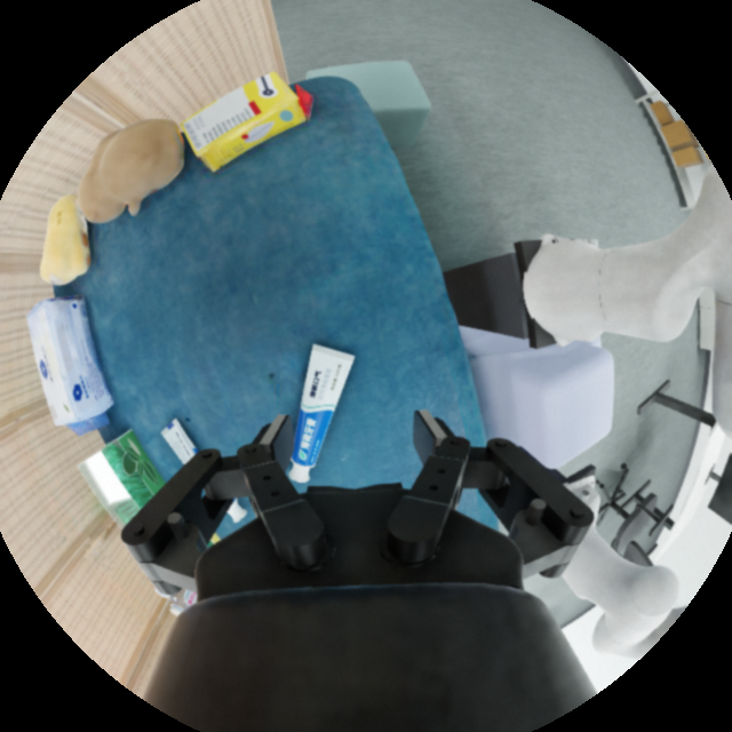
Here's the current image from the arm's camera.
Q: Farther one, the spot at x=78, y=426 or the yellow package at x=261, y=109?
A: The spot at x=78, y=426
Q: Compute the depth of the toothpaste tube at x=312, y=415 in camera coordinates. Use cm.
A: Around 36.6 centimetres
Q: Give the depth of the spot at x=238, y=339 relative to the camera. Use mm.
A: Around 361 millimetres
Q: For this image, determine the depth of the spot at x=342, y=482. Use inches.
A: Around 16.6 inches
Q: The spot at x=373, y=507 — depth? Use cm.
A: Around 7.3 centimetres
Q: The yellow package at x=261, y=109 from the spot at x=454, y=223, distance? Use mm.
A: Around 1001 millimetres
